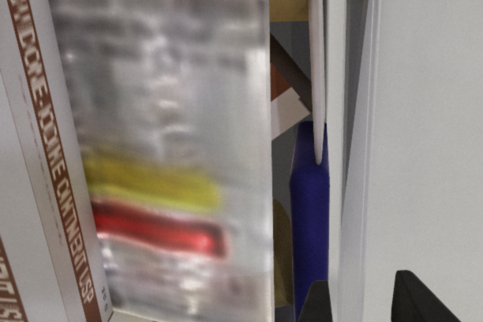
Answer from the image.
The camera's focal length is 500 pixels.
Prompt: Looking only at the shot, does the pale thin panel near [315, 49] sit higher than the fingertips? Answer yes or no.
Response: yes

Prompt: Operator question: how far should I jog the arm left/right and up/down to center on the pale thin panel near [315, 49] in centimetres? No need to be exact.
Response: 1cm left; 4cm up

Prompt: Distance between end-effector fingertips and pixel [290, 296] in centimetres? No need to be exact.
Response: roughly 7cm

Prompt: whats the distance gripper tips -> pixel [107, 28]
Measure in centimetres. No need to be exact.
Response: roughly 8cm

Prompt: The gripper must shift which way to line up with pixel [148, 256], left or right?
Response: left

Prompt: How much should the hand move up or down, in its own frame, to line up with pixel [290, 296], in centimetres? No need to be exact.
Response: 5cm down

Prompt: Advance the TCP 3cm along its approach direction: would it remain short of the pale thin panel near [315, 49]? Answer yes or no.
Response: yes

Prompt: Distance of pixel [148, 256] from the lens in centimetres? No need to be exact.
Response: roughly 13cm

